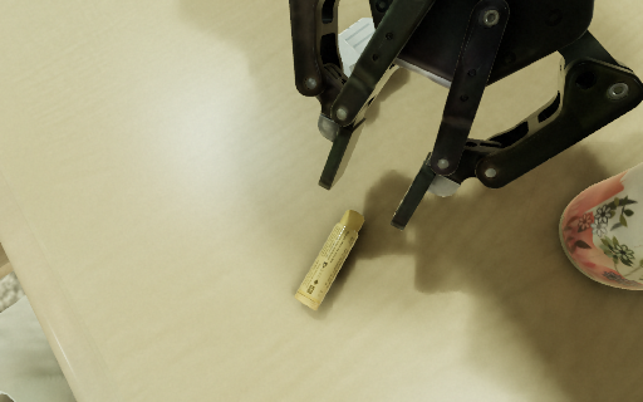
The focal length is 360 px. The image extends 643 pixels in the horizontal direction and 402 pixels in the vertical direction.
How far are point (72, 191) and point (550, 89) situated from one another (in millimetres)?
351

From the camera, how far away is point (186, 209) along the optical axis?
247mm

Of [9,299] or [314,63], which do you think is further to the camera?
[9,299]

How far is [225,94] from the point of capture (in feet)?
0.894

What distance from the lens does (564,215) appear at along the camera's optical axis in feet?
0.750

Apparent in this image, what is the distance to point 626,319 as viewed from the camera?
0.217m

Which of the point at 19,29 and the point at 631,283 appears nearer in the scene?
the point at 631,283

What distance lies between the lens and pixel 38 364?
13.09 inches

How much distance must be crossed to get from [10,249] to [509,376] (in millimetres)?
328

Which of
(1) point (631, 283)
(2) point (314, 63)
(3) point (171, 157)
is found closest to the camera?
(2) point (314, 63)

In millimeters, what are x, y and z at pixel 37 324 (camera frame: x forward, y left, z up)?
(411, 324, -141)

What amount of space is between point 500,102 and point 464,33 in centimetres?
15.4

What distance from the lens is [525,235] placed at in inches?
9.20

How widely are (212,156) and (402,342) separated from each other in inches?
6.96

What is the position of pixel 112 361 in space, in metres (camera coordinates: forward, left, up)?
(0.220, 0.127, -0.097)

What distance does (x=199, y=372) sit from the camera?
21.6 cm

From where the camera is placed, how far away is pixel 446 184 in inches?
6.48

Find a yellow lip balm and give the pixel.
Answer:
[334,246]
